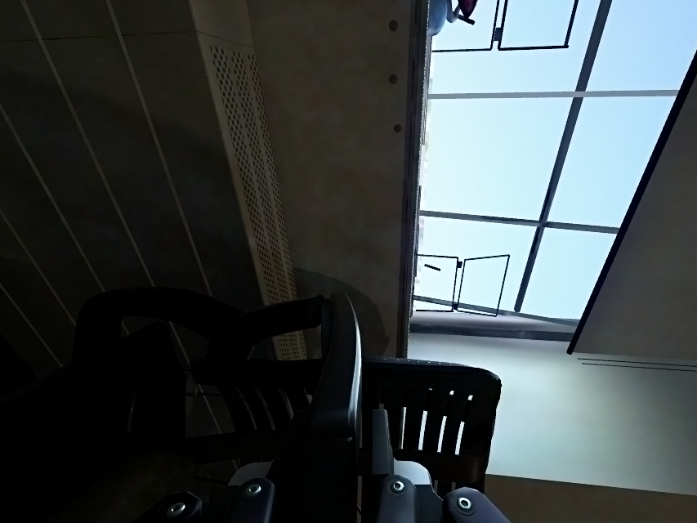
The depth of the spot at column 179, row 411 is 449 mm.
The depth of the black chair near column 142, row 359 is 368 mm.
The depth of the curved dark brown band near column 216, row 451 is 347 mm.
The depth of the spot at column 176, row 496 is 88 mm.
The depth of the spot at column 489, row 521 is 74 mm.
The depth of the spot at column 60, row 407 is 285 mm.
